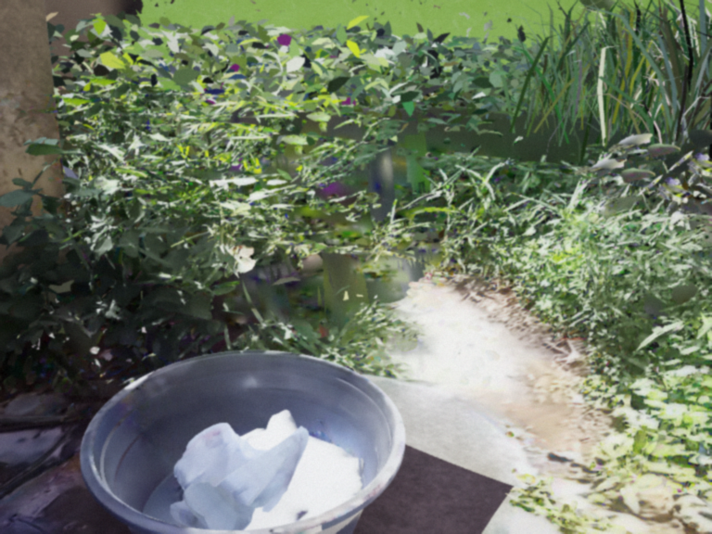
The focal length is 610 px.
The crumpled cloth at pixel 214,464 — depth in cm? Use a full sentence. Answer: In this image, the depth of the crumpled cloth at pixel 214,464 is roughly 112.8 cm.
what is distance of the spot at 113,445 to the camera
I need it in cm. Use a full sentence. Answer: From the viewpoint of this photo, the spot at 113,445 is 108.4 cm away.
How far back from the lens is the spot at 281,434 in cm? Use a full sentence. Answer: Along the camera's viewing axis, the spot at 281,434 is 117.3 cm out.
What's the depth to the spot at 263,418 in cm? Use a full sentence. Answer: Judging by eye, the spot at 263,418 is 133.1 cm from the camera.
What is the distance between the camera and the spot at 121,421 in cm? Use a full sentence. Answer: Seen from the camera, the spot at 121,421 lies at a depth of 113.0 cm.
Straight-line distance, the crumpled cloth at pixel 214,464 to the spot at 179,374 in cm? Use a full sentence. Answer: The 3D distance between the crumpled cloth at pixel 214,464 and the spot at 179,374 comes to 22.5 cm.
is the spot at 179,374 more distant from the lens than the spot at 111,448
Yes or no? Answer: Yes.
